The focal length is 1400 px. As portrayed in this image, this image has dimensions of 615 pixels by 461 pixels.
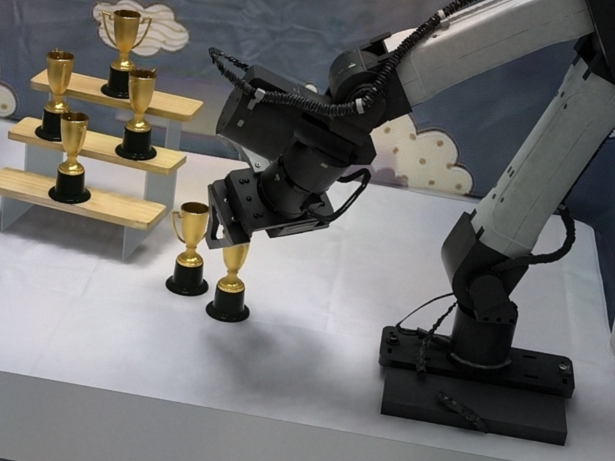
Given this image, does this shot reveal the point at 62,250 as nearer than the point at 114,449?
No

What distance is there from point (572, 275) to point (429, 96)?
0.501 meters

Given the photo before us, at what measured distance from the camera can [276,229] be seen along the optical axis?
1377mm

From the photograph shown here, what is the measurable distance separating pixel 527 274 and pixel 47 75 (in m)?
0.611

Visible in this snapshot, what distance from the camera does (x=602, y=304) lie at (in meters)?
1.635

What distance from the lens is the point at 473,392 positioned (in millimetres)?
1386

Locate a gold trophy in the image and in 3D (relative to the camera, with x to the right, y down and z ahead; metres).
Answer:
[230,300], at (-0.081, 0.074, 1.476)

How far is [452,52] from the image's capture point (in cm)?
125.9

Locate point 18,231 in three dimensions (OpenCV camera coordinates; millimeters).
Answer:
(-332, 1, 1602)

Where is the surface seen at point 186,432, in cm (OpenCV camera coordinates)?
(-11.6, 19.4, 134.3)

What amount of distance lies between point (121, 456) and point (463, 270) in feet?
1.242

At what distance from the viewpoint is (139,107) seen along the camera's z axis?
1.567 meters

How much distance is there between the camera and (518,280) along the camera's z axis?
1.358 metres

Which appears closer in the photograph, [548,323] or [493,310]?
[493,310]

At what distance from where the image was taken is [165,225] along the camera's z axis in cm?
166.8

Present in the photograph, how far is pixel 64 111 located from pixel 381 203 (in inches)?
17.91

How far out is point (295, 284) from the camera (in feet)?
5.174

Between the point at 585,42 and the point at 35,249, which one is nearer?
the point at 585,42
